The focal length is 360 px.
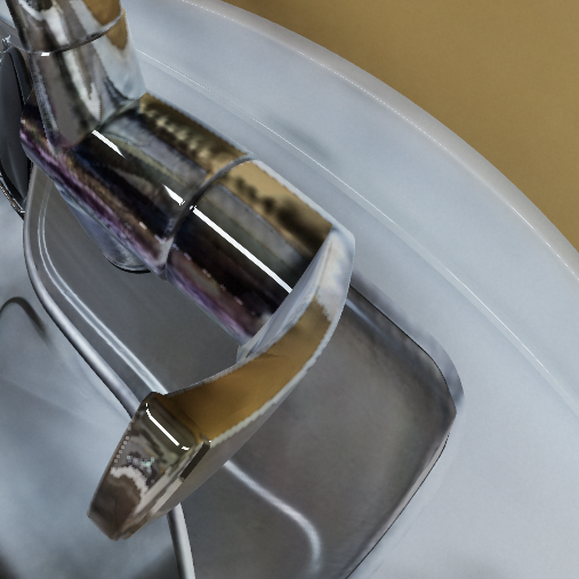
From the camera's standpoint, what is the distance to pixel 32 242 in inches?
6.39

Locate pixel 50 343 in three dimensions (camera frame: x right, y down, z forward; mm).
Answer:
(-245, 56, 306)

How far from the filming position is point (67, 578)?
0.707 ft

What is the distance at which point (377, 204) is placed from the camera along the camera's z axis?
197 mm

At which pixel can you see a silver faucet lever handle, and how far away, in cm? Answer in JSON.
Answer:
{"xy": [243, 233], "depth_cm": 8.0}

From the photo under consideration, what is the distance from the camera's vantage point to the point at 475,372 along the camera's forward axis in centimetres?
17.1

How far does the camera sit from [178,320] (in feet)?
0.527

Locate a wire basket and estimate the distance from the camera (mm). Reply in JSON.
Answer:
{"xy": [16, 208], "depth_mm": 212}

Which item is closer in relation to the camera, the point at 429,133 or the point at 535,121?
the point at 535,121

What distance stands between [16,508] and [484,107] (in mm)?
481

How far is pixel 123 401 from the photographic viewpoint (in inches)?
5.72

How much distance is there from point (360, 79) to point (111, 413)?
337mm

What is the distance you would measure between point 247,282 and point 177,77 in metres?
0.219

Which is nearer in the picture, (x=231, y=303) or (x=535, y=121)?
(x=231, y=303)

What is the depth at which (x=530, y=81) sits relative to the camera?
0.343 feet

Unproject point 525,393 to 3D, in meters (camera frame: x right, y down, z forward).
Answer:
(0.140, 0.061, 0.172)

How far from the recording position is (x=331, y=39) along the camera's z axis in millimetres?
151

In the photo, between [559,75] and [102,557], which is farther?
[102,557]

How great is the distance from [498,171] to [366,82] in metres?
0.077
